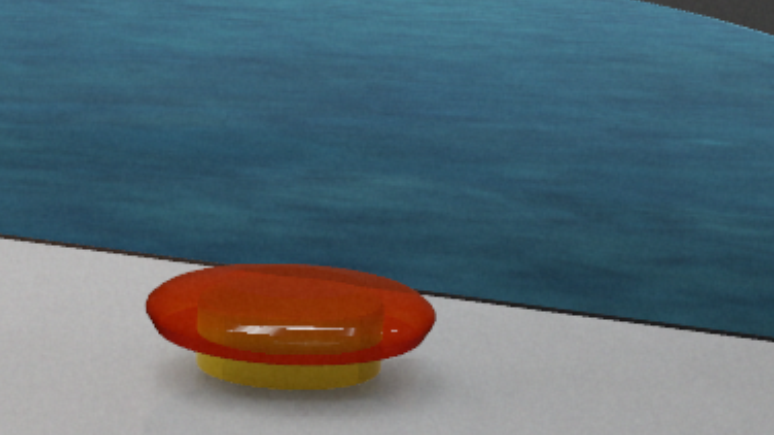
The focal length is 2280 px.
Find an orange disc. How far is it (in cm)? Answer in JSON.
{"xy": [229, 332], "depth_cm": 21.3}
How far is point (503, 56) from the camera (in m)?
0.530
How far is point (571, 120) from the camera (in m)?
0.439
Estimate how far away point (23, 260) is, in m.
0.271
